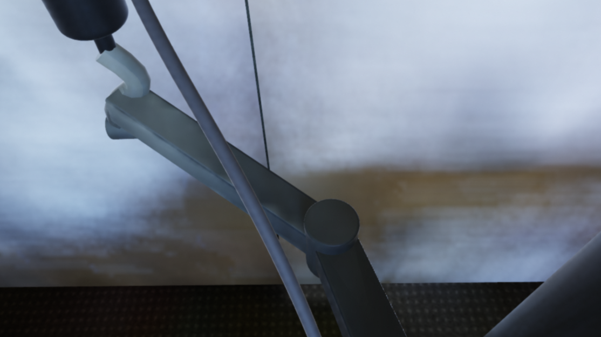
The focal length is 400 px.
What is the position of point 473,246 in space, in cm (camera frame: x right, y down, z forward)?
(45.9, 20.8, 105.9)

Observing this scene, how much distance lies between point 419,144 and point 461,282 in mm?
704

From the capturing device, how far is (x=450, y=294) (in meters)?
1.226

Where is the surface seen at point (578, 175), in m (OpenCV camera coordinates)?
(0.568, 0.014, 0.821)

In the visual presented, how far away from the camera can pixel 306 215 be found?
0.173 m

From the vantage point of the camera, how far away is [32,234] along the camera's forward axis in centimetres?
99.8

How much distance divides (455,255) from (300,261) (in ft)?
1.402

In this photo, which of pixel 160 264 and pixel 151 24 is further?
pixel 160 264

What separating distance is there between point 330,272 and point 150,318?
47.41 inches

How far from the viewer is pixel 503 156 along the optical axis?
0.774 m

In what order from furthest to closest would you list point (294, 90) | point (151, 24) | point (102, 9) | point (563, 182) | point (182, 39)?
point (563, 182)
point (294, 90)
point (182, 39)
point (102, 9)
point (151, 24)

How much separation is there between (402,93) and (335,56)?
5.28 inches

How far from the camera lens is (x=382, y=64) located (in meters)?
0.606

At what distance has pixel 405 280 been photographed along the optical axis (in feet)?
4.022

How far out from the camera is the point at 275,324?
1.178 meters

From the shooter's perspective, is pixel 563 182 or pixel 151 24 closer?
pixel 151 24

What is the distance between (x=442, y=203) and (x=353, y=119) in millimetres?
348

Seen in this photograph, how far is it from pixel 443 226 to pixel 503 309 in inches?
17.30

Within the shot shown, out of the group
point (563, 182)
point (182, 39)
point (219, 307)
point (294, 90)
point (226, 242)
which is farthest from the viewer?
point (219, 307)

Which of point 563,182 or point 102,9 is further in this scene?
point 563,182

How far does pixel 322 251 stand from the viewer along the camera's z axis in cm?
16.8

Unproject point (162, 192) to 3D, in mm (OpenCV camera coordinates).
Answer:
(-299, 53, 862)

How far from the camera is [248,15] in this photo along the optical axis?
1.788 feet
